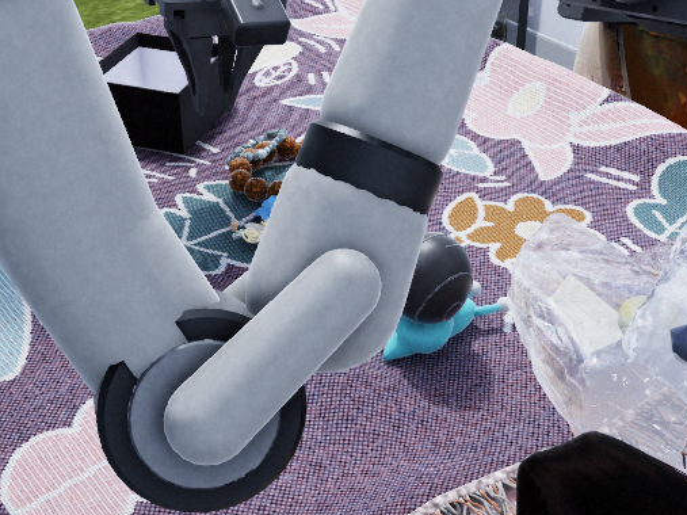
Question: Tell me the distance from the viewpoint to the clear plastic bag at <583, 325>.
Answer: roughly 711 mm

Question: Judging by depth only, is the grey blue bead bracelet at <271, 133> nearer to the viewer than pixel <29, 433>? Reply YES or NO.
Answer: NO

Question: how far apart pixel <187, 363> and the clear plastic bag at <583, 325>
Answer: roughly 306 mm

Question: Depth order question: does pixel <271, 77> come after pixel <151, 263> going away from the camera? Reply YES or NO.
Answer: YES

Question: what is distance of pixel <187, 363> to the camera
Answer: roughly 486 mm

